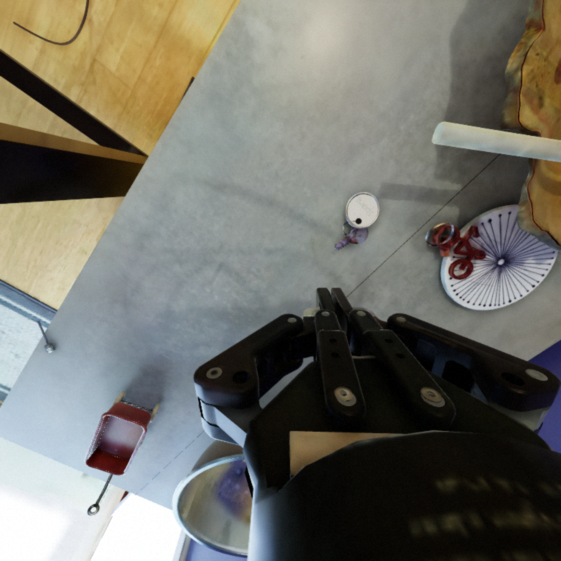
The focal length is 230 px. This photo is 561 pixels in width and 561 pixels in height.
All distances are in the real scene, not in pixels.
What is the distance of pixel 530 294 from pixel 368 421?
295mm

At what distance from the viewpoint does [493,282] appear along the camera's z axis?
0.23 m

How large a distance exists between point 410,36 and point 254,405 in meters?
0.26

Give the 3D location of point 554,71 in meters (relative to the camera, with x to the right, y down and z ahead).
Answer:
(0.168, -0.128, 0.144)

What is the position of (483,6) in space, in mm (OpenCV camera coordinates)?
(141, -191, 163)

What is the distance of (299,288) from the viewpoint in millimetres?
241

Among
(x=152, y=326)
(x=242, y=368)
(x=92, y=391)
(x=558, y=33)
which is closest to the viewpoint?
(x=242, y=368)

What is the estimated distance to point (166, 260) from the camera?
9.04 inches

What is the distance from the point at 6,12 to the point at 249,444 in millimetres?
1374

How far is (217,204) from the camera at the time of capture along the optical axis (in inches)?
8.29

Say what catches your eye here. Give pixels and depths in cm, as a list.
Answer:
- small red trinket [472,229]: 20.7 cm
- white round disc [512,269]: 22.6 cm
- red trolley [123,433]: 28.2 cm
- key [359,211]: 20.9 cm

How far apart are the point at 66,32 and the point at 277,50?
42.21 inches

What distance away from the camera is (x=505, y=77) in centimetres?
13.6

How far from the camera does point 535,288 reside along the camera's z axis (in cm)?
24.2

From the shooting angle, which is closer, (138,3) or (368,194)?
(368,194)

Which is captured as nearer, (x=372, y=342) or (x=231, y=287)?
(x=372, y=342)

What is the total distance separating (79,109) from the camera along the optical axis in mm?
711

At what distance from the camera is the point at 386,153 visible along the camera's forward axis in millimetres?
196
